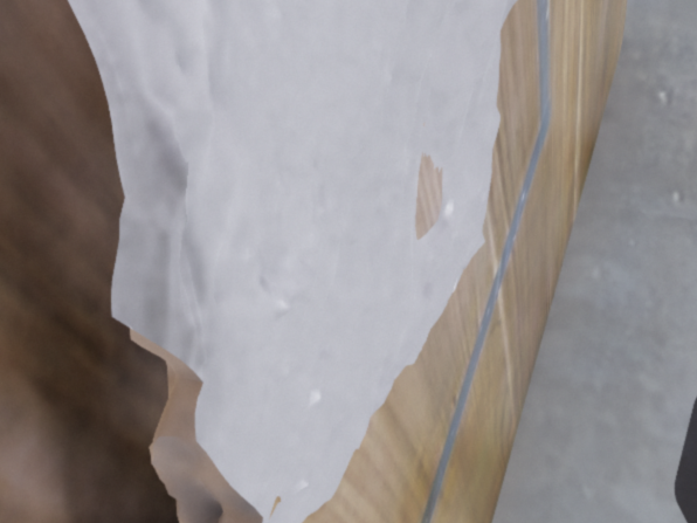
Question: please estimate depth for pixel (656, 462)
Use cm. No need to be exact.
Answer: 59 cm

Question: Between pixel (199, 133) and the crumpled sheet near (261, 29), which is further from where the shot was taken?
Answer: The crumpled sheet near (261, 29)

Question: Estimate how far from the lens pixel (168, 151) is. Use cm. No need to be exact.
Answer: 10 cm

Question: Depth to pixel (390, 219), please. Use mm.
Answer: 231 mm

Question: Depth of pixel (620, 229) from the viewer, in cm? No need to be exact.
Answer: 67 cm

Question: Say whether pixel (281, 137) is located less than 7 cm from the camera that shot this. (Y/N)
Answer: N

